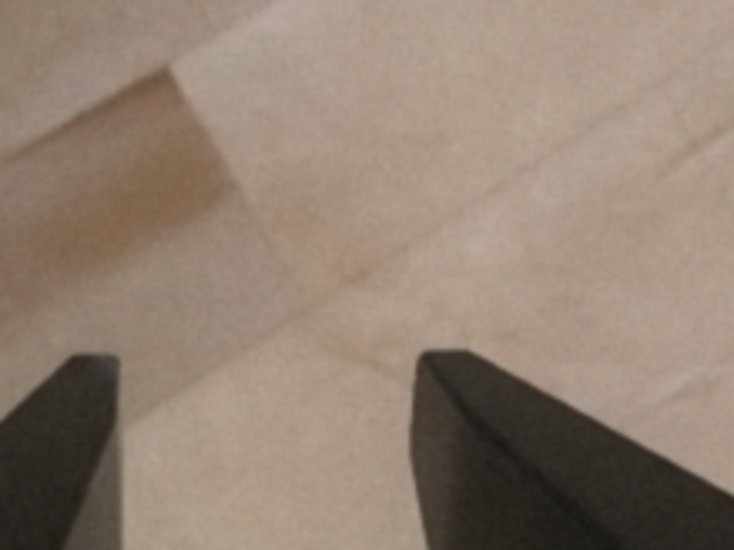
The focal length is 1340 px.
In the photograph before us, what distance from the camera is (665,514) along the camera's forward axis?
3.21 inches

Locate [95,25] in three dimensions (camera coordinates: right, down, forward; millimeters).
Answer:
(-41, -38, 201)

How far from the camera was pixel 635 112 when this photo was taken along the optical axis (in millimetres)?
231

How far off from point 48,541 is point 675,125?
0.178 meters

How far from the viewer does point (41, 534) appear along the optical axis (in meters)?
0.074

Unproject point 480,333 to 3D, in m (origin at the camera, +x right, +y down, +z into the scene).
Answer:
(0.018, 0.009, 0.224)

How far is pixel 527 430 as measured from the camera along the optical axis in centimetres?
9.4

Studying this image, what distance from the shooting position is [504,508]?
9.2cm

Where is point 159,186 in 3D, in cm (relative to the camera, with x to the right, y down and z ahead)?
(-3.2, -1.4, 20.5)

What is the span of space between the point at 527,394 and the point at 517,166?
127 millimetres

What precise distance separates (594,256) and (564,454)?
143 millimetres

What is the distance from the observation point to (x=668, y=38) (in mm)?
232

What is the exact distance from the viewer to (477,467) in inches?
3.76

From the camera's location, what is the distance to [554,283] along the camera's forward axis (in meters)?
0.228

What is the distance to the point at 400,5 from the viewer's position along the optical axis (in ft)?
0.711
